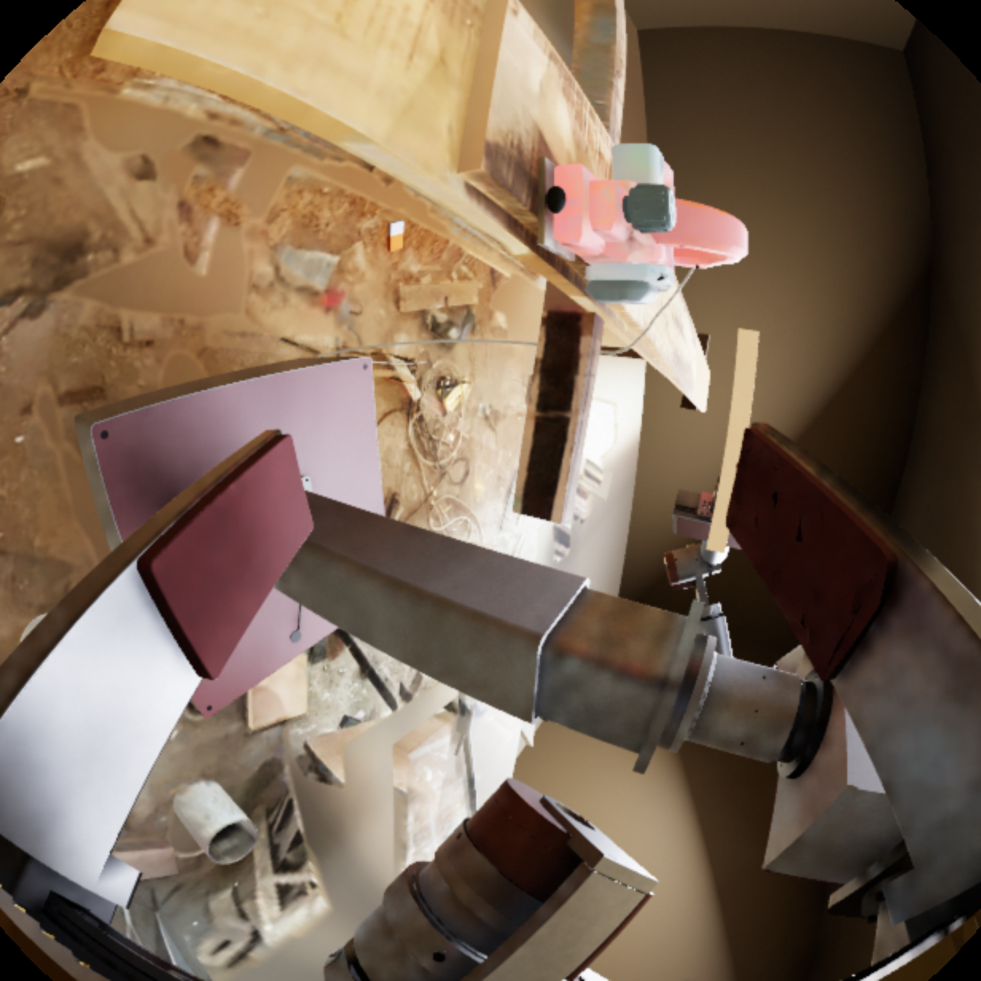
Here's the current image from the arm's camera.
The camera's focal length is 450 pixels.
What does the arm have to do, in the gripper's frame, to bring its fingertips to the plank at (394, 13)?
Answer: left: 0.069 m / up: 0.210 m / forward: 0.178 m
What is the projected distance from the fingertips to the long yellow stained plank at (511, 115) along the approach direction?
Answer: 0.252 m
Find the left/right offset of the red electric planer at (610, 231) relative to the tips of the gripper.
Answer: right: 0.072 m
left or right for the surface at (427, 3)
Answer: left
In this wrist-cam shot, is the surface at (666, 172) right of the fingers? Return a boolean.
Answer: true
Measure the sideways offset of the surface at (502, 70) from the jaws.
Answer: left: 0.010 m
What's the distance to the red electric planer at (610, 231) from the camera position?
Answer: 0.288 m
